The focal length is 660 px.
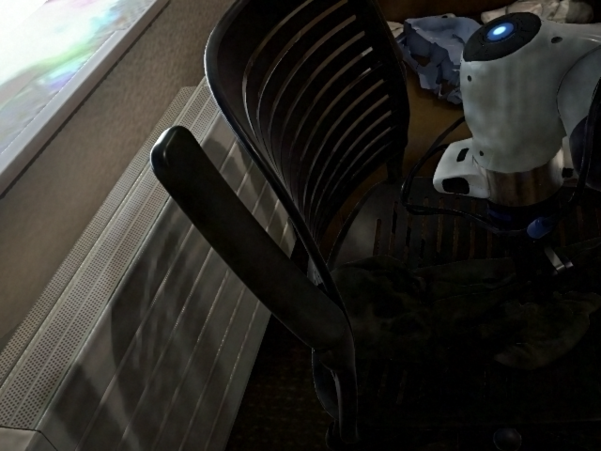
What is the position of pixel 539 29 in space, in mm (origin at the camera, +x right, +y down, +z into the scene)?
(207, -169, 572)

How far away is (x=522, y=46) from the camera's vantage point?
1.861 ft

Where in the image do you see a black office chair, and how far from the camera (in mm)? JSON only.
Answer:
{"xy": [184, 176], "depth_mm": 515}

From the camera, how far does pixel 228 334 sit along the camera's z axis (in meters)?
1.177

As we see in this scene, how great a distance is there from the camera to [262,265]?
56.7 centimetres

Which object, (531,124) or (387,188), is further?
(387,188)

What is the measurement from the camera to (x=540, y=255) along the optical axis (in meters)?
0.720

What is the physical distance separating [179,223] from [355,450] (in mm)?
421

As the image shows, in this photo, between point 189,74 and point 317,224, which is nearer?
point 317,224

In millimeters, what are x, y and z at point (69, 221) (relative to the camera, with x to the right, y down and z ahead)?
(-338, -6, 968)

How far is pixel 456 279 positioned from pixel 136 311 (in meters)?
0.442

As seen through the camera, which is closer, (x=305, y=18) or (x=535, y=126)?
(x=535, y=126)

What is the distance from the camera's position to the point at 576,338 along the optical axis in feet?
2.694

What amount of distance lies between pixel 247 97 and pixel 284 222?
0.780 meters

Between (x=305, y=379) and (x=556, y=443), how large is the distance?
546 millimetres

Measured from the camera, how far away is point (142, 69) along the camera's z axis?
1160 mm

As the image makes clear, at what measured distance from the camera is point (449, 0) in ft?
5.142

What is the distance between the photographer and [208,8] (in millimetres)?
1419
